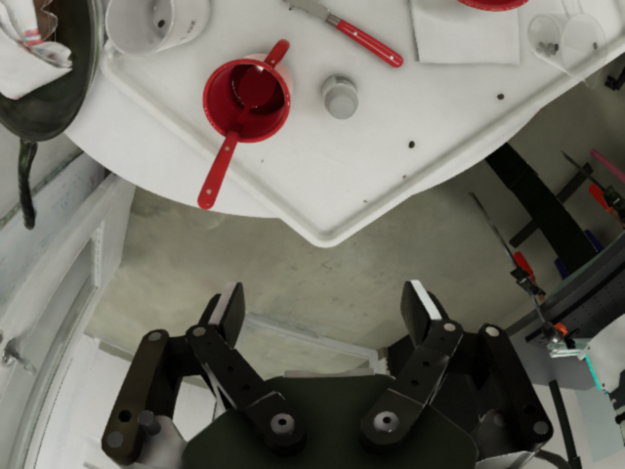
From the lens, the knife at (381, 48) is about 0.289m away.
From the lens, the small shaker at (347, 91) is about 0.282m away.
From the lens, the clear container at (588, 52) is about 0.206m away.
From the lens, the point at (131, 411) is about 0.070m away.
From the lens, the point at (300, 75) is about 0.326m away.
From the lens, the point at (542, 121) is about 0.980m away.
